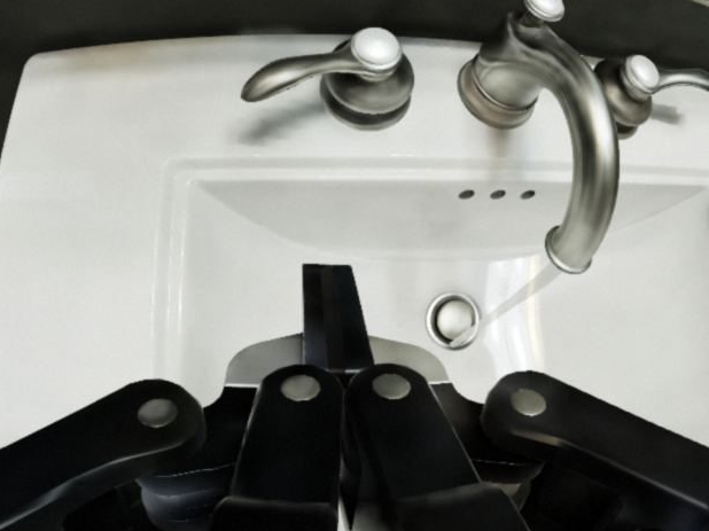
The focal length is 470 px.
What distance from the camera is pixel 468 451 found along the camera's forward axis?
0.195ft

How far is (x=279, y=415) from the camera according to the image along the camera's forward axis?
0.056 m

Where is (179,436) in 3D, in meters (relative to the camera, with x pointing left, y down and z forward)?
(0.020, 0.021, 0.051)

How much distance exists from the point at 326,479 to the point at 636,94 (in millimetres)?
354

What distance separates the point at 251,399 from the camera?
0.218 ft

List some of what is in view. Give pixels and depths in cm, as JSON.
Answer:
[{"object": "faucet handle", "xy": [378, 57], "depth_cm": 25.2}]

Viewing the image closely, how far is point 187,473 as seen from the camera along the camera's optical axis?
52 millimetres

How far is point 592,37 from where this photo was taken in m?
0.318

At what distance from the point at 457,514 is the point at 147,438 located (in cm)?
3.6

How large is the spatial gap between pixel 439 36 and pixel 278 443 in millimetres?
345

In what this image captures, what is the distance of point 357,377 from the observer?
64mm

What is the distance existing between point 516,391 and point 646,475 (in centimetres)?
2.2

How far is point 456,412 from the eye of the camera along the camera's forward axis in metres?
0.066

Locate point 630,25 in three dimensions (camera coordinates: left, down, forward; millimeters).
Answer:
(-230, -182, 298)

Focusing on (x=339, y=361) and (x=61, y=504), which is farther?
(x=339, y=361)

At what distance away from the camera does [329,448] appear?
0.170 feet
